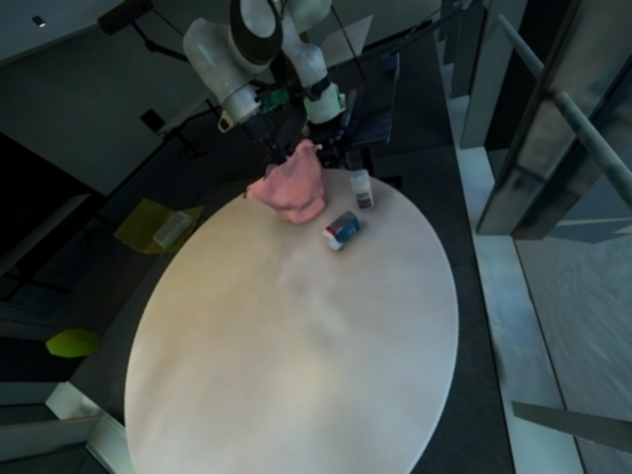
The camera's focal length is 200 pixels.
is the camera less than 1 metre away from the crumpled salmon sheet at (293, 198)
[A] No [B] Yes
[B]
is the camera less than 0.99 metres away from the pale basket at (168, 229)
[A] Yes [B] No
[B]
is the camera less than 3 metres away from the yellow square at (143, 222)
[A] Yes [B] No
[A]
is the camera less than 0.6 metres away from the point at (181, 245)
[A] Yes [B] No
[B]
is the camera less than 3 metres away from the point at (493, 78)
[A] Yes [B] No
[A]
